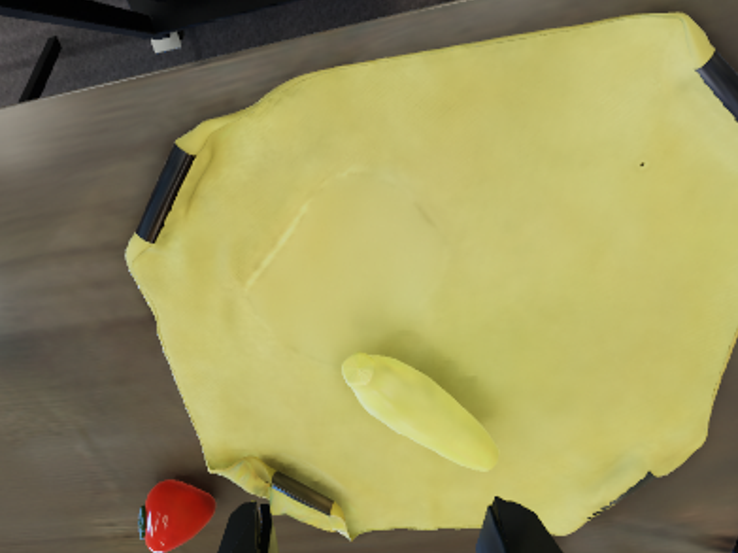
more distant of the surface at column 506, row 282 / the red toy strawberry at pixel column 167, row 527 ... The red toy strawberry at pixel column 167, row 527.
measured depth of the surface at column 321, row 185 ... 0.176 m.
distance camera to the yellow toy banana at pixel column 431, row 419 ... 0.198 m.
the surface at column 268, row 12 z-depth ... 0.764 m.
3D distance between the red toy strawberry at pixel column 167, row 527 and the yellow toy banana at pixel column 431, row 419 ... 0.178 m.
